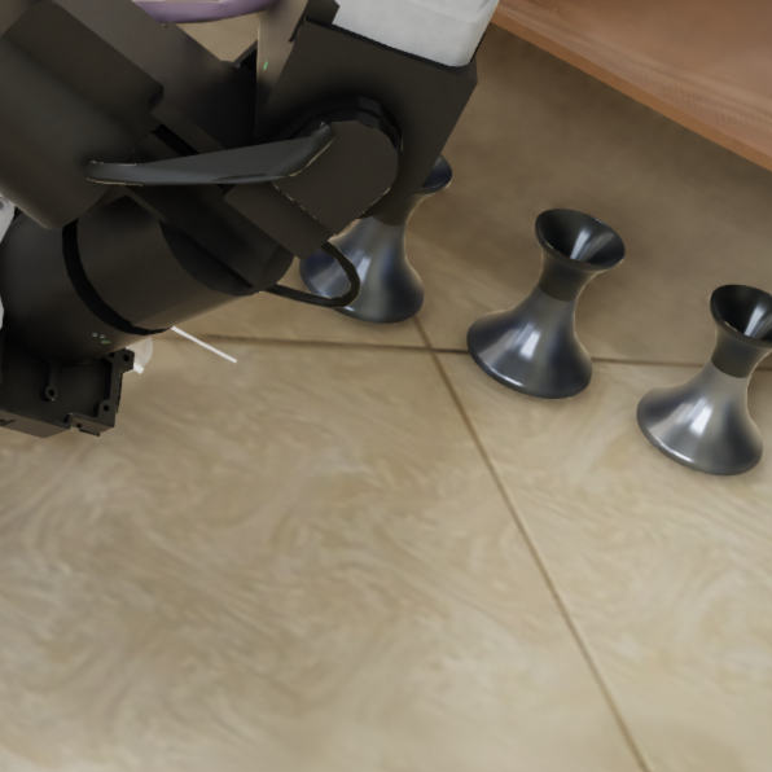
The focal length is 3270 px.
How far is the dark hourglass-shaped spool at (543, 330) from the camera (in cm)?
130.1
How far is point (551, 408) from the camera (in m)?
1.31
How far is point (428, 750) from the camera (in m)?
1.13
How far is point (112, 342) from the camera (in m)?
1.11
